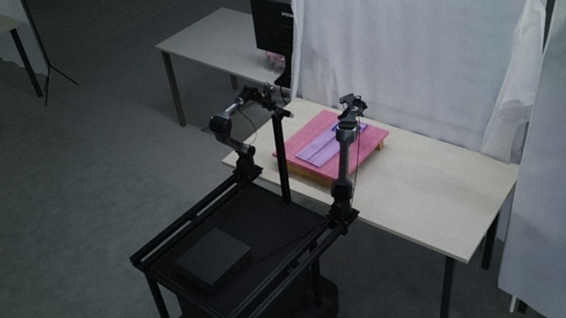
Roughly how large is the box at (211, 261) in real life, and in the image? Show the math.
Physical span ≈ 27.1 cm
Opposite edges: (191, 281), (235, 238)
Span in pixels = √((235 − 191)² + (281 − 238)²) = 62 px
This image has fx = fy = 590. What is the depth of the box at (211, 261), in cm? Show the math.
Distance from the camera = focal length × physical span / span in pixels = 590 × 27.1 / 62 = 257.9 cm
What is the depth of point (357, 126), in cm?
266.2
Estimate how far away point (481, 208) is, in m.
2.757
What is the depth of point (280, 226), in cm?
279.8
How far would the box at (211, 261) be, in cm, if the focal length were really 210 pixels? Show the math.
Distance from the camera = focal length × physical span / span in pixels = 210 × 27.1 / 62 = 91.8 cm
